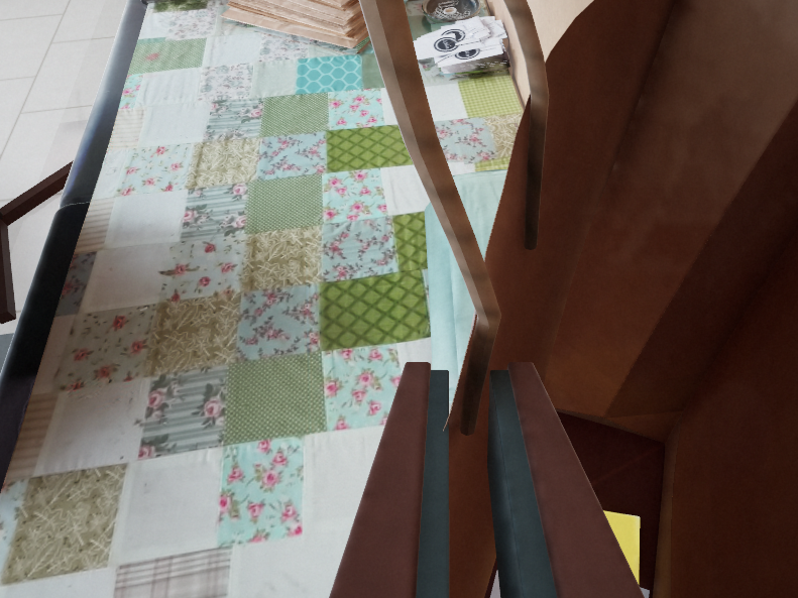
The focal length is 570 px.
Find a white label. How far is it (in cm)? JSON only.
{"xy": [489, 47], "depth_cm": 78.7}
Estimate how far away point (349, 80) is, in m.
0.80
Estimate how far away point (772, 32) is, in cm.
15.0
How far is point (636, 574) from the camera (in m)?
0.35
